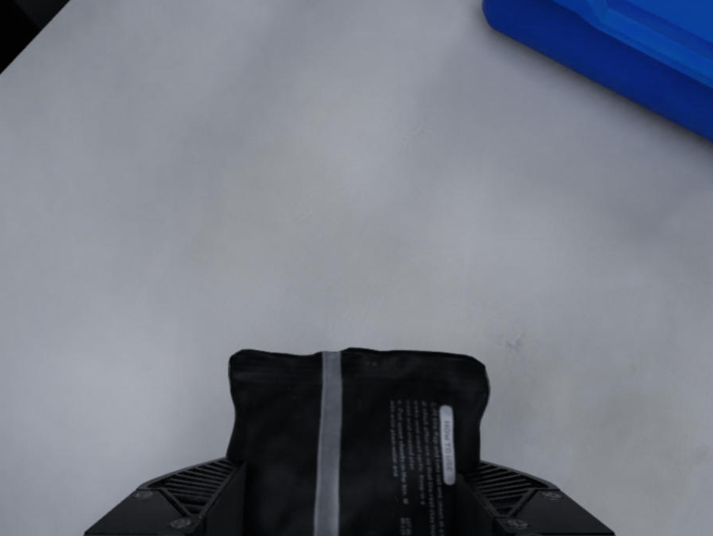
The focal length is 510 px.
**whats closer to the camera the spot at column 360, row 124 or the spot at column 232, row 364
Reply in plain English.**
Looking at the spot at column 360, row 124 and the spot at column 232, row 364, the camera sits closer to the spot at column 232, row 364.

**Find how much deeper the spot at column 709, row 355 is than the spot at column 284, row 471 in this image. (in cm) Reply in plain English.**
The depth offset of the spot at column 709, row 355 relative to the spot at column 284, row 471 is 11.5 centimetres.

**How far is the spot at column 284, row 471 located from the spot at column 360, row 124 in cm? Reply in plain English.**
Measured in 3D, the distance from the spot at column 284, row 471 to the spot at column 360, row 124 is 20.6 centimetres.

